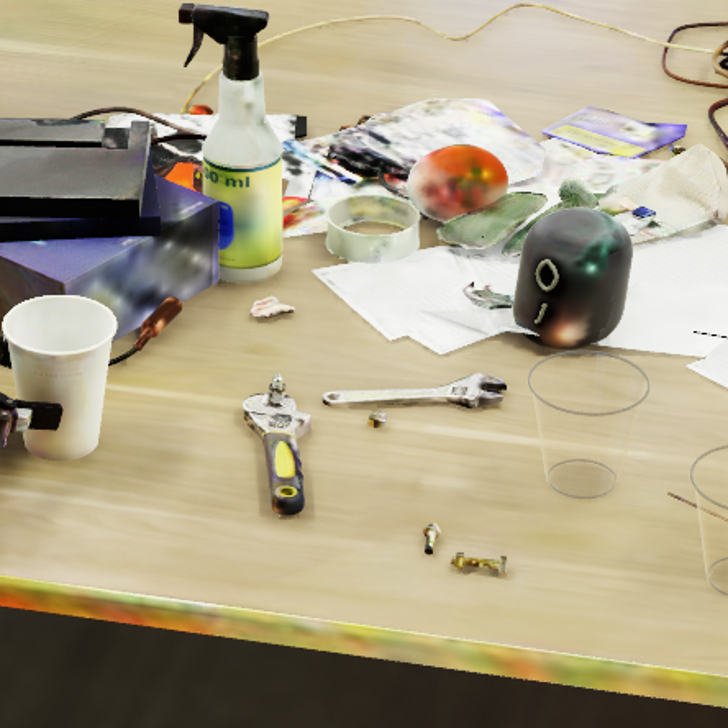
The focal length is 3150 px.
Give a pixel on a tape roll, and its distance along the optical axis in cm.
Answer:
(356, 248), 276.7 cm

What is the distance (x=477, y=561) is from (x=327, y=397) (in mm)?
266

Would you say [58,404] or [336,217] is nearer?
[58,404]

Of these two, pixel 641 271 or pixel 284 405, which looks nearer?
pixel 284 405

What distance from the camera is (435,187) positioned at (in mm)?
2800

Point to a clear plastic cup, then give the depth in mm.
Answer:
(599, 405), 2489 mm

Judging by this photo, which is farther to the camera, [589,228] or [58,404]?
[589,228]

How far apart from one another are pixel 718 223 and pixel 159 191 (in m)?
0.511

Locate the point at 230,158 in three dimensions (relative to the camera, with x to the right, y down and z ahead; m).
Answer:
(-0.114, -0.175, 2.679)

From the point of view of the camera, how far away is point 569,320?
2626 mm

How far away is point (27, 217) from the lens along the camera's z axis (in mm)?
2625

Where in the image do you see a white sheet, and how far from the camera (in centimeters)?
[722, 279], 276.1 centimeters

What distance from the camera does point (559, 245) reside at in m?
2.607

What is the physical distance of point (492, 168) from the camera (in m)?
2.807

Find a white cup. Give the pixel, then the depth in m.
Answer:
[81,330], 2.505 m

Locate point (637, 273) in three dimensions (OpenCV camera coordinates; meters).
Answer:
(0.240, -0.080, 2.767)

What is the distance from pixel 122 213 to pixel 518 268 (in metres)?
0.336

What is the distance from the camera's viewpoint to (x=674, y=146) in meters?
2.972

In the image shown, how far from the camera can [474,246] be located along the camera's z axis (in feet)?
9.103

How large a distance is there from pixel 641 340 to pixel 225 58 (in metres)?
0.426

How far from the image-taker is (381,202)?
283.1 cm
